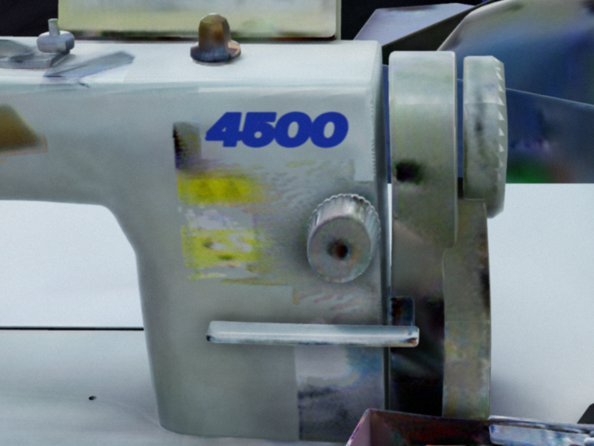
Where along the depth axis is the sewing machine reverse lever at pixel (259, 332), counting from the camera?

86.9 centimeters

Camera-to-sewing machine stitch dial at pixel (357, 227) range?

83.9 centimeters

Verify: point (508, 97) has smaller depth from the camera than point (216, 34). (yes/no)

no

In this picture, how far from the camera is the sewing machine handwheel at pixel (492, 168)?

84.2 centimeters

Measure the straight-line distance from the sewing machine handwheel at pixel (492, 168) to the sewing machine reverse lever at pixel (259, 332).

15.4 centimeters

